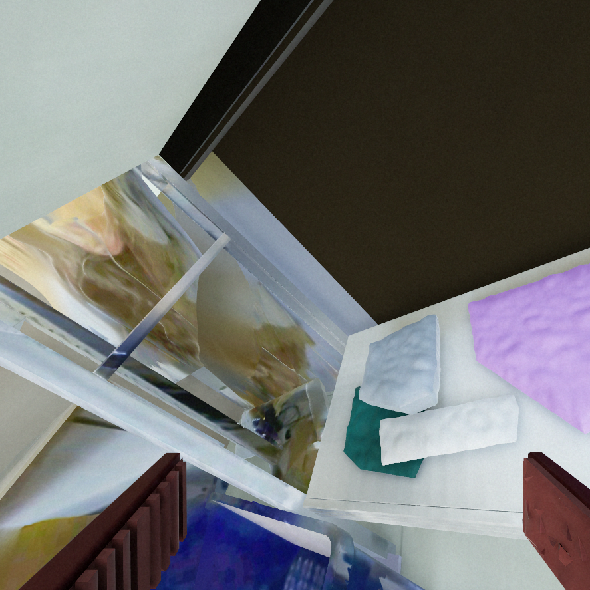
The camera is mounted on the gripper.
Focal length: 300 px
How far is it from the blue-grey crumpled parcel at (416, 360) over to the white flat packet at (467, 433)? -> Around 120 mm
Edge to edge, how wide is the white flat packet at (467, 433)? -> Around 62 mm
Between the white flat packet at (467, 433) and the blue-grey crumpled parcel at (416, 360), which is at greater depth? -> The blue-grey crumpled parcel
